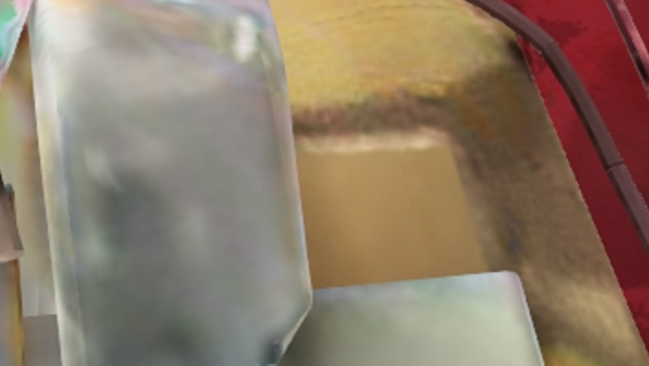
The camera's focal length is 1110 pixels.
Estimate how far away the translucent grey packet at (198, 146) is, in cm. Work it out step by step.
Physical size ≈ 4.0 cm
Endpoints: (40, 163), (294, 137)
Size in pixels = √((294 - 40)² + (163 - 137)²) = 255 px
Depth = focal length × physical size / size in pixels = 1110 × 4.0 / 255 = 17.4 cm
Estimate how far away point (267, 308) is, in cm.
16.9
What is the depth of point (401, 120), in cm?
27.6
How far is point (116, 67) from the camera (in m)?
0.172
